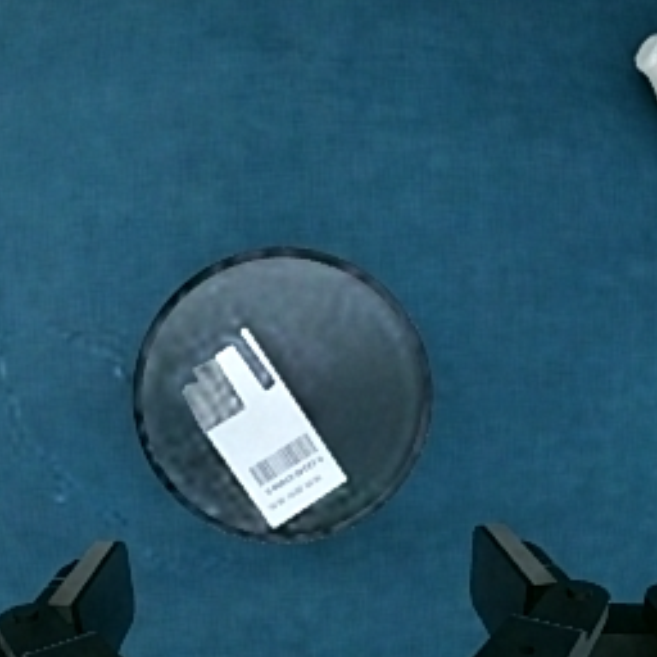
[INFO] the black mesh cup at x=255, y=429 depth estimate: 16.2 cm
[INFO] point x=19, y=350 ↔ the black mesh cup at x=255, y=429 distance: 15.1 cm
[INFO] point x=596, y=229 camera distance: 27.1 cm
